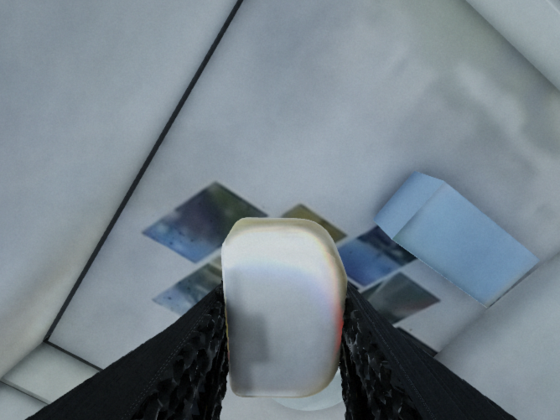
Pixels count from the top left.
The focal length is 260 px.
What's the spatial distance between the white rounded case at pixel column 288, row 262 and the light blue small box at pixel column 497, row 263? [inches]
~4.4 inches
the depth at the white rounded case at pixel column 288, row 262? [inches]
~2.8 inches
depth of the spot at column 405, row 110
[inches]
~4.8 inches
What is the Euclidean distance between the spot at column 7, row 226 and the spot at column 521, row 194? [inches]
~8.4 inches
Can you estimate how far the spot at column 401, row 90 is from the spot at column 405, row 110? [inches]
~0.4 inches
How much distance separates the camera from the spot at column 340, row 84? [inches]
~4.7 inches
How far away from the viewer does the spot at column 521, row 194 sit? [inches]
~5.2 inches
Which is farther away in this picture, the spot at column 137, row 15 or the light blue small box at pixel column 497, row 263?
The light blue small box at pixel column 497, row 263
